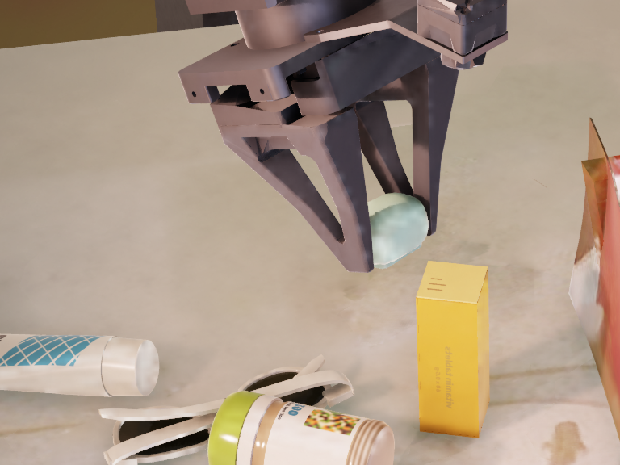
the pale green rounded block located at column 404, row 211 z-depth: 1.15m
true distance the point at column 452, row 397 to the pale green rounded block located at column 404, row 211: 0.18m
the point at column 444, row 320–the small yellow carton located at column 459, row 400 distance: 0.05m
